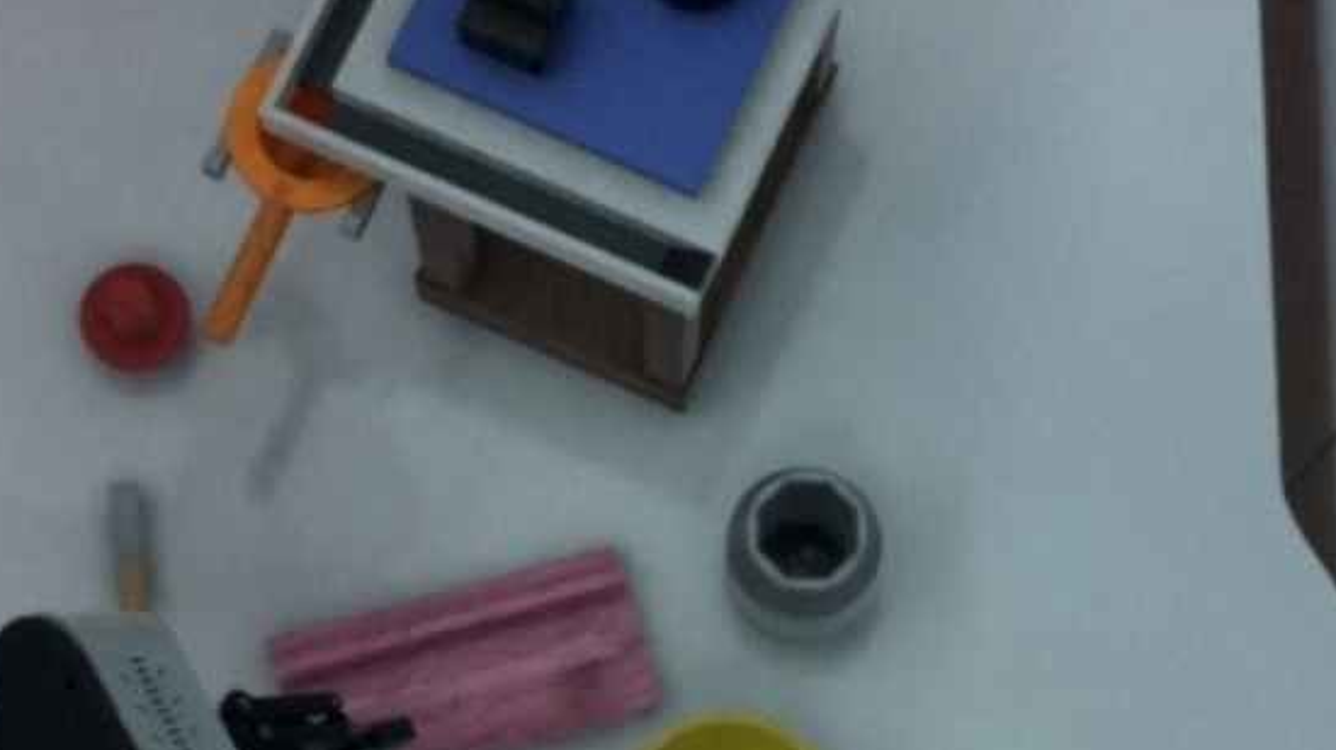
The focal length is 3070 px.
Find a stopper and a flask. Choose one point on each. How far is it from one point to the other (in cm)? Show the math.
Stopper: at (122, 321), depth ≈ 103.2 cm
Flask: at (829, 523), depth ≈ 104.7 cm
Difference across the image ≈ 24.8 cm
Depth difference = 104.7 - 103.2 = 1.5 cm
Straight-line distance = √(difference across the image² + depth difference²) = √(24.8² + 1.5²) = 24.8 cm
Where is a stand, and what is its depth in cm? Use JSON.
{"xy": [620, 270], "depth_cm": 93.5}
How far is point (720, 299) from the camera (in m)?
1.05
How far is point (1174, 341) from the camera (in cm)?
108.3
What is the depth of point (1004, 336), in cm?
108.1
